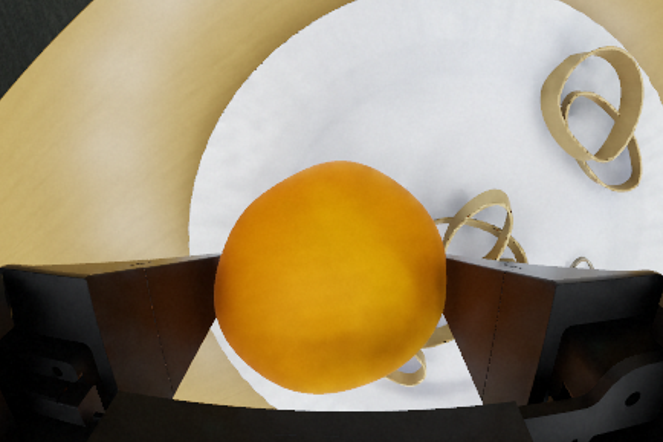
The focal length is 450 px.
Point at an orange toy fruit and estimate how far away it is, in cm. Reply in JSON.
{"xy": [309, 273], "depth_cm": 10.4}
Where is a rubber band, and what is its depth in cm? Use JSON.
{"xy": [480, 201], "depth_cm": 16.1}
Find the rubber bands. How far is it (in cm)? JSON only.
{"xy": [620, 124], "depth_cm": 15.3}
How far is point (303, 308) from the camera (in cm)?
10.2
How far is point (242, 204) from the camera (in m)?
0.174
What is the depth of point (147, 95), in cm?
17.8
